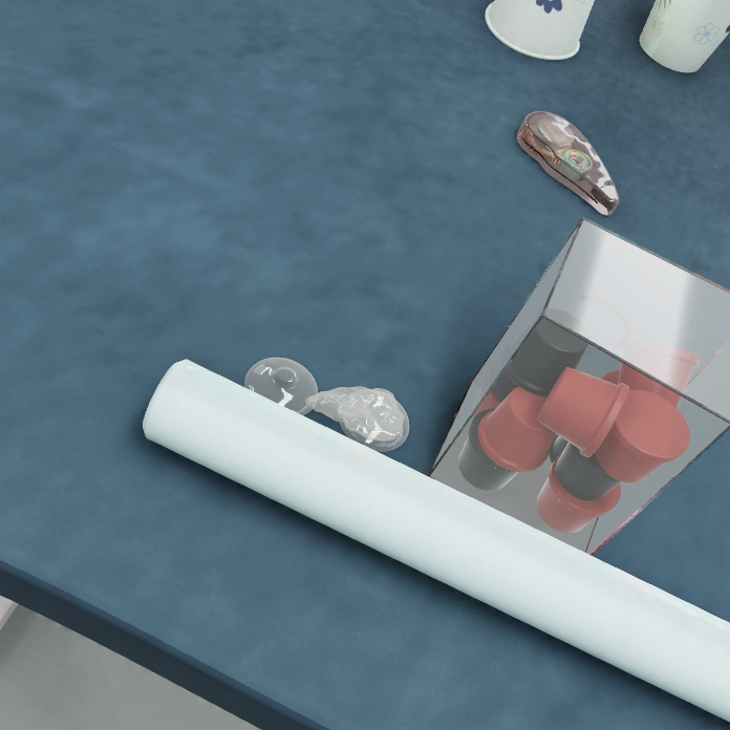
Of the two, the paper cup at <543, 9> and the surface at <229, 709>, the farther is the paper cup at <543, 9>.
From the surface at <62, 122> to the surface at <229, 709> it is 12.7 inches.
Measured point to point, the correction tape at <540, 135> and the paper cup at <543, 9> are 4.9 inches apart.
